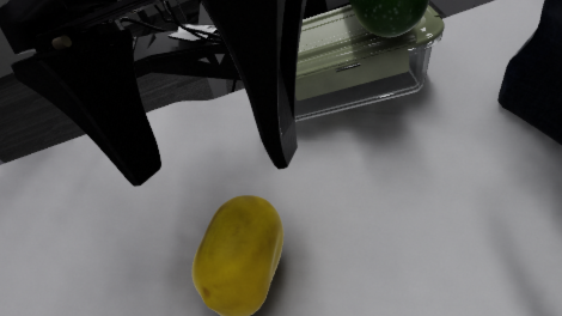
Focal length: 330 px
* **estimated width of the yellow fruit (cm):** 4
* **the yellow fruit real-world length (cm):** 7
